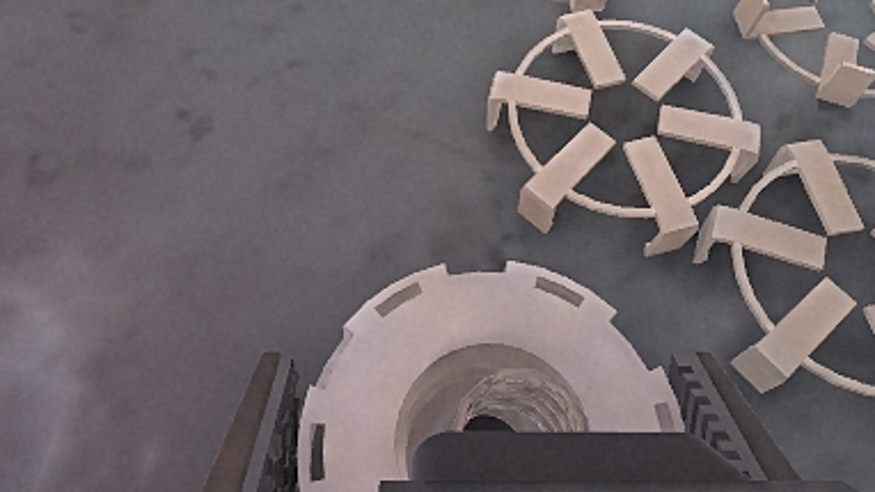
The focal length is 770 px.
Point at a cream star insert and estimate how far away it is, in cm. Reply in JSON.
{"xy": [507, 85], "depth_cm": 18.3}
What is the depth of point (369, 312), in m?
0.134
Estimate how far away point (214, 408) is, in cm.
16.1
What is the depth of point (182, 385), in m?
0.163
